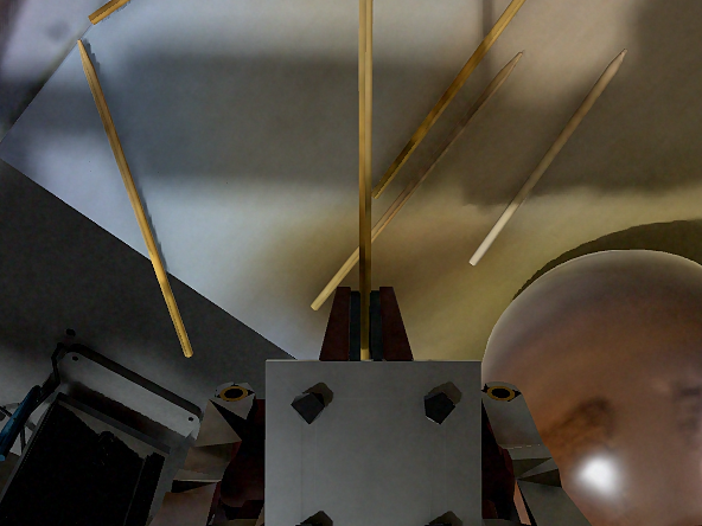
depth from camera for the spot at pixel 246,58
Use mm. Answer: 287 millimeters
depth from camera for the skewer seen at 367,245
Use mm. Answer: 213 millimeters
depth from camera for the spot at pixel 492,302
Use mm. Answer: 348 millimeters
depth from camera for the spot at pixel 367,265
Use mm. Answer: 215 millimeters
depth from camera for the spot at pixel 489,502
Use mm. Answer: 131 millimeters
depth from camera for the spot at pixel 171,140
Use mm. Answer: 306 millimeters
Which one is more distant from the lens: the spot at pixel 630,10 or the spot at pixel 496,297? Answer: The spot at pixel 496,297
